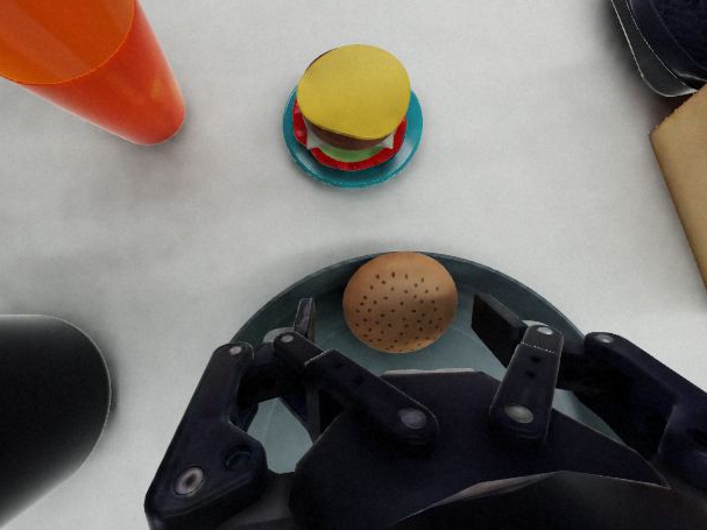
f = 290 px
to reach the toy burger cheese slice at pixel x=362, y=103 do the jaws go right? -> No.
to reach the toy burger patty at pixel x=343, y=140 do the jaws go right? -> No.
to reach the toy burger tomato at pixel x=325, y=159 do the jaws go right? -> No.
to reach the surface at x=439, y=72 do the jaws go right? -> Yes.
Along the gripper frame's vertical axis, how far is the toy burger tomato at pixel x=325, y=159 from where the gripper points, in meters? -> 0.081 m up.
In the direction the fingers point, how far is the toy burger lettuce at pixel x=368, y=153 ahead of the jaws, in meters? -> 0.044 m.
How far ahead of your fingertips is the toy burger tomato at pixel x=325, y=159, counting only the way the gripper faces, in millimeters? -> 49 mm.
